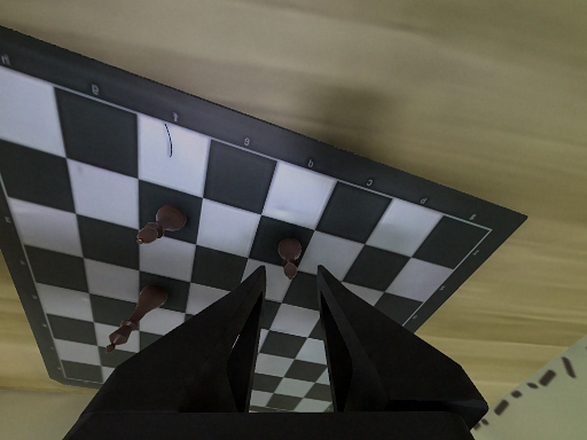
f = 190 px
Measured at the fingertips, my distance to pixel (276,163) is 0.066 metres.
For the fingertips to be even with pixel (140,26), the arm must advance 0.038 metres.
The sideways correction needed to align the end effector with pixel (268,8) is 0.011 metres to the left.
For the arm to point straight at pixel (140,26), its up/down shift in the gripper's own frame is 0.126 metres up.
The remaining forward travel before the fingers are even with pixel (268,8) is 0.038 metres.
